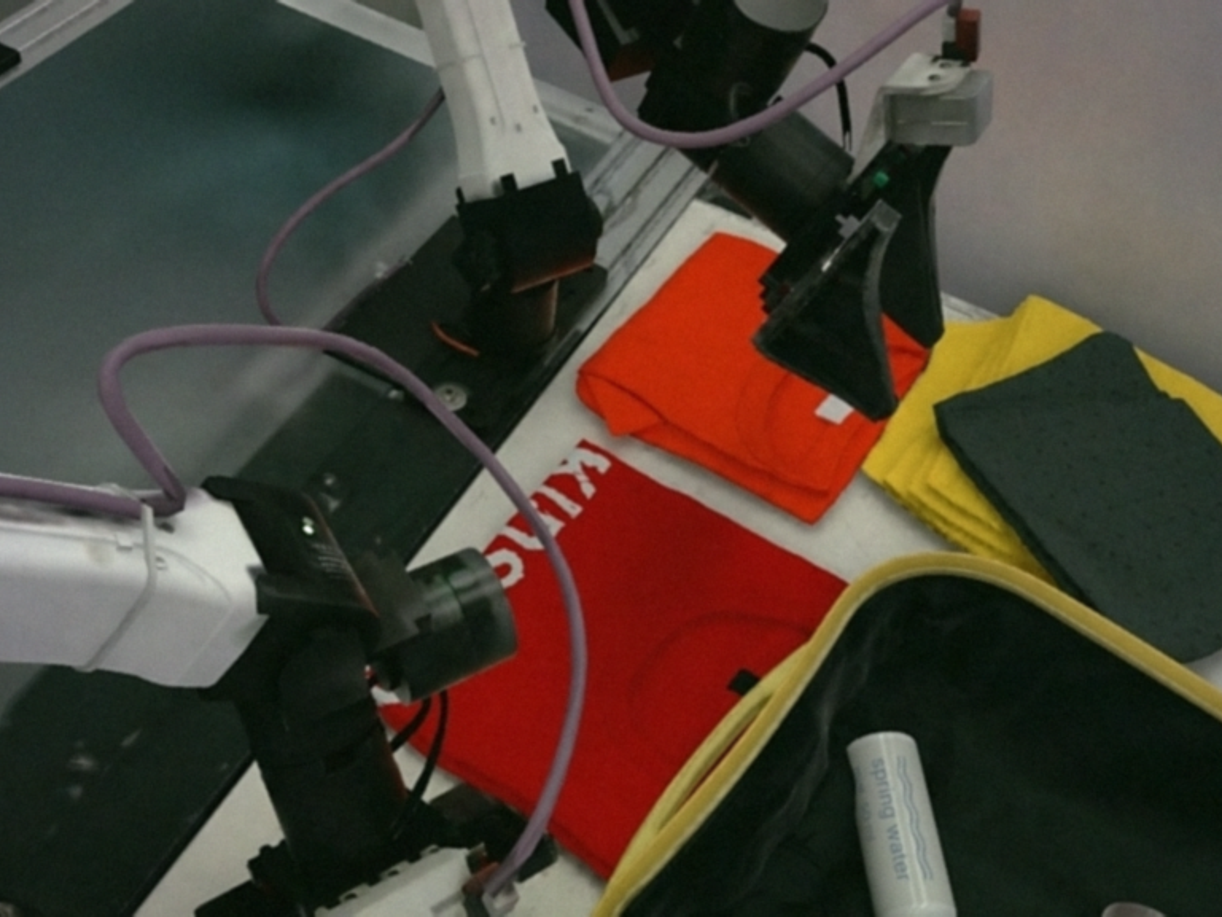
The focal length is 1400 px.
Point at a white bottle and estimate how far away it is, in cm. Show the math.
Location: (880, 788)
Edges: (859, 836), (933, 821)
Apparent span = √((933 - 859)² + (836 - 821)²) = 76 px
Actual span ≈ 4.3 cm
Depth = focal length × actual span / apparent span = 1400 × 4.3 / 76 = 79.2 cm
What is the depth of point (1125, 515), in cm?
97.8
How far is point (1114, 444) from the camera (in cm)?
102.3
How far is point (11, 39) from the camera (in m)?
1.210
